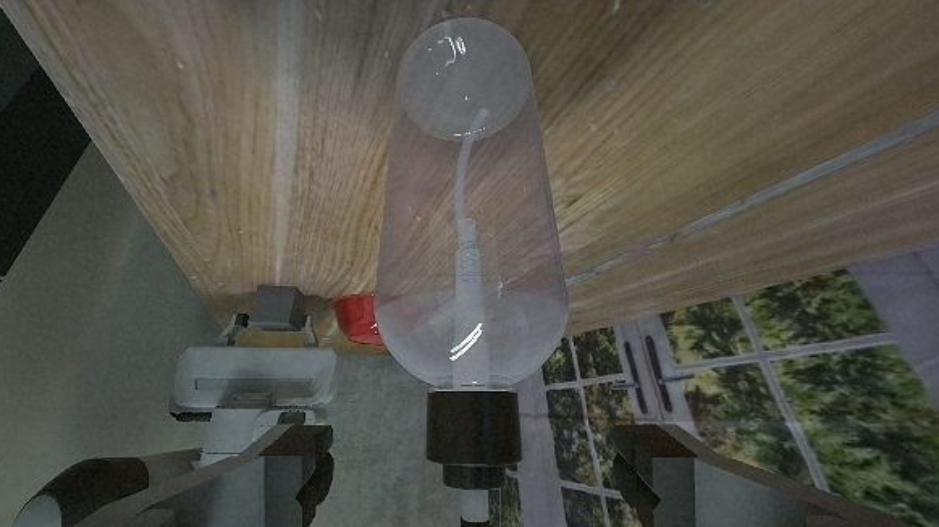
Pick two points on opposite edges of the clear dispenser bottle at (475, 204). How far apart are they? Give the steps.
Real size ~ 6.0 cm
Edge pixels: (384, 204), (552, 204)
Apparent size = 552 - 384 = 168 px
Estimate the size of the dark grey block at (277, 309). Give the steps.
Real size ~ 6.5 cm
Edge pixels: (277, 331), (279, 286)
Apparent size = sqrt((279 - 277)**2 + (331 - 286)**2) = 45 px
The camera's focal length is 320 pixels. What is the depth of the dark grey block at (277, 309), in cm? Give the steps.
Distance from the camera = focal length * real size / apparent size = 320 * 6.5 / 45 = 46.2 cm
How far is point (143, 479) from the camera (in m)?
0.325
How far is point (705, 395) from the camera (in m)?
0.493
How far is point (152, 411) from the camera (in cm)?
76.0
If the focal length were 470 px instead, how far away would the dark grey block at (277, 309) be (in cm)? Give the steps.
Distance from the camera = focal length * real size / apparent size = 470 * 6.5 / 45 = 67.9 cm
